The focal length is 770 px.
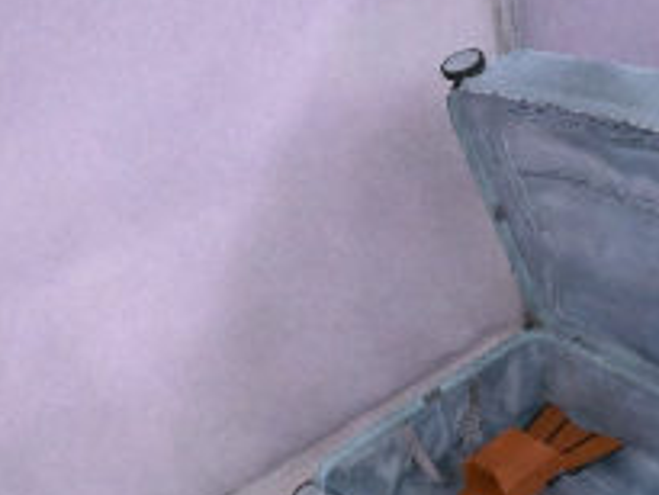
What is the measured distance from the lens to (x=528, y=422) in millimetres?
1038

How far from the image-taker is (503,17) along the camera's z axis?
1081mm

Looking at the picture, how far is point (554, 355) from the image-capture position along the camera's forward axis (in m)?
1.06

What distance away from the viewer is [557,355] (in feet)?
3.45

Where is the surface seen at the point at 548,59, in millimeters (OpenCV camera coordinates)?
(239, -211, 811)

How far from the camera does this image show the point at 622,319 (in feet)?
3.09

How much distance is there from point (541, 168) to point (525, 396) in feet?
1.22

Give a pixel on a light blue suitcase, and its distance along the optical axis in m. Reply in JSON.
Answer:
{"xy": [628, 155], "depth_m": 0.721}

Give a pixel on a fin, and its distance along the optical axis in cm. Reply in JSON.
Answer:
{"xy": [532, 470], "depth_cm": 90.1}

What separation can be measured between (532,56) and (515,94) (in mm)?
94

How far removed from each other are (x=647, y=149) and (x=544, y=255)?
1.029ft

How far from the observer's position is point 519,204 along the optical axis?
93.7cm

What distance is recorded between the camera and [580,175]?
83.1 centimetres

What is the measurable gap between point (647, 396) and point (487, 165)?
14.51 inches

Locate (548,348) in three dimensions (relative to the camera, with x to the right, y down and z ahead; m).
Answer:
(0.314, 0.144, 1.066)

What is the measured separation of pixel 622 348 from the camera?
0.97m
